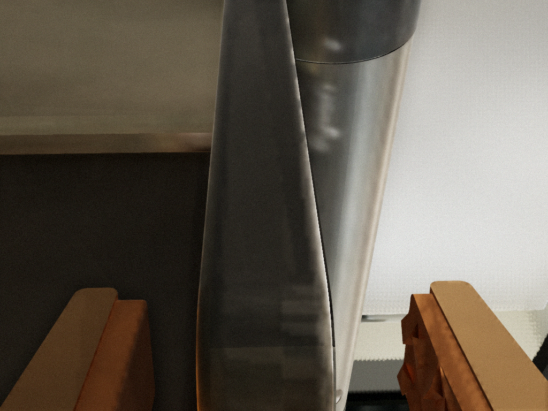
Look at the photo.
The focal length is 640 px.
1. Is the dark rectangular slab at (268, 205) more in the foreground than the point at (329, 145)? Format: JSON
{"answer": true}
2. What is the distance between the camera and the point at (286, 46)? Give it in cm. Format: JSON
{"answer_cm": 7}
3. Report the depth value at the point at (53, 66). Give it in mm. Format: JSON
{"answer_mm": 123}
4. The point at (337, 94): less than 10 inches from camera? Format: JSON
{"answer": true}
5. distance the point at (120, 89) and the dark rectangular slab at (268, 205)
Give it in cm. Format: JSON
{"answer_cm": 8}
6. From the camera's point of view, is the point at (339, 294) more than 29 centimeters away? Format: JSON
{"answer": false}
